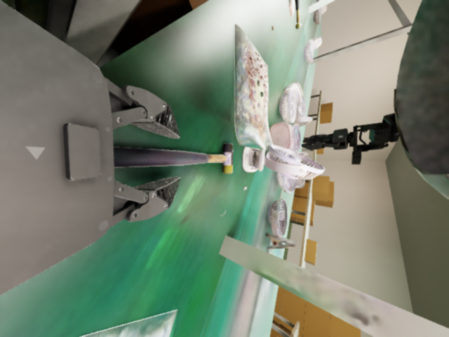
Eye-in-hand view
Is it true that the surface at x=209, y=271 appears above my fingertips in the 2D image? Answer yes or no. no
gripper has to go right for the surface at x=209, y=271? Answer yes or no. yes
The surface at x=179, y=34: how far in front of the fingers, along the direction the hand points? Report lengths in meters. 0.019 m
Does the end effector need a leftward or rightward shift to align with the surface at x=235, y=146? right
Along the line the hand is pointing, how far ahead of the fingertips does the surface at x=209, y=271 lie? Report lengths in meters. 0.085 m
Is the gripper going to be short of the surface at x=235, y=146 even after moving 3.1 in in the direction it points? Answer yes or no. yes
